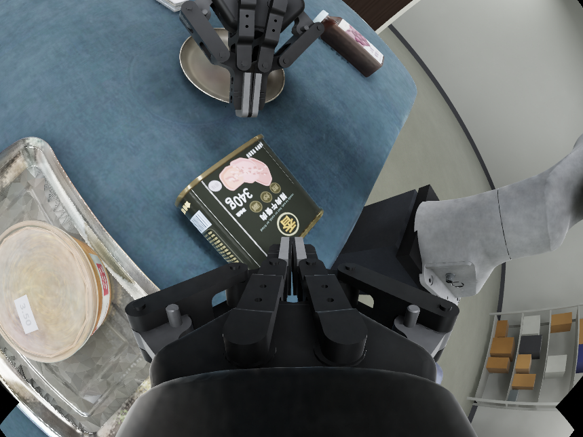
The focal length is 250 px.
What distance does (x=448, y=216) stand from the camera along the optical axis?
0.32 metres

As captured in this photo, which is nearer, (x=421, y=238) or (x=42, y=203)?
(x=42, y=203)

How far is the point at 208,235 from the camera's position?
183 mm

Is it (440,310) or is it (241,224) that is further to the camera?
(241,224)

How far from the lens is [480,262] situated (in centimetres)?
28.6

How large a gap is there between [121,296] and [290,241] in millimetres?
146

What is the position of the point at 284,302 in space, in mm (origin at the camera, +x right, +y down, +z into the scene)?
(-3, 31, 88)

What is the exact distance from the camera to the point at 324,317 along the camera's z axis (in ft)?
0.21

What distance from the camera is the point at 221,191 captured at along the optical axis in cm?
17.6

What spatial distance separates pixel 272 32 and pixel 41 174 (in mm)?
233

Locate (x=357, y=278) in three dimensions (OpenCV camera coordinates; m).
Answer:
(0.028, 0.026, 0.102)

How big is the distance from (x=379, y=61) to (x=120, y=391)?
1.951 ft

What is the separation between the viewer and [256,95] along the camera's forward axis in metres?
0.18

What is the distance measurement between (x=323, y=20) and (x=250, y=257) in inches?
17.27

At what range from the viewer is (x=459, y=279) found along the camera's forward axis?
33.2cm

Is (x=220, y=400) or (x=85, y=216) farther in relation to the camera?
(x=85, y=216)

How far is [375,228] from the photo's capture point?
0.44 m
